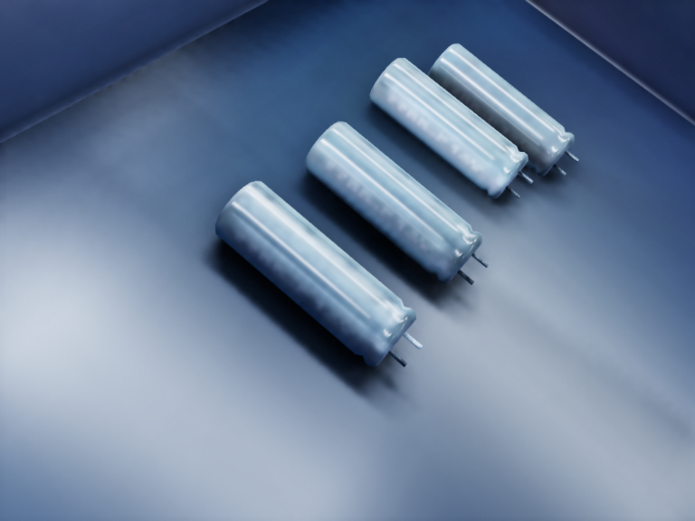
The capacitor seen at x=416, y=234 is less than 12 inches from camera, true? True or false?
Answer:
true
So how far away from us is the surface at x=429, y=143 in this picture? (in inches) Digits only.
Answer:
7.6
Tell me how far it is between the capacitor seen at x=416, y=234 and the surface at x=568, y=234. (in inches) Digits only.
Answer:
2.2
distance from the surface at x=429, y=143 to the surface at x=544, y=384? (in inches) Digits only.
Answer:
2.6
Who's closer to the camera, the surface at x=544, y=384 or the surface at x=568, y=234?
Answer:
surface at x=544, y=384
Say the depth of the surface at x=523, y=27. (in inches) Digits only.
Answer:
10.1
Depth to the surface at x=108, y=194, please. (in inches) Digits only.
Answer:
6.0
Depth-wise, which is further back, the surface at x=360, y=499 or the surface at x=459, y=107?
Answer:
surface at x=459, y=107
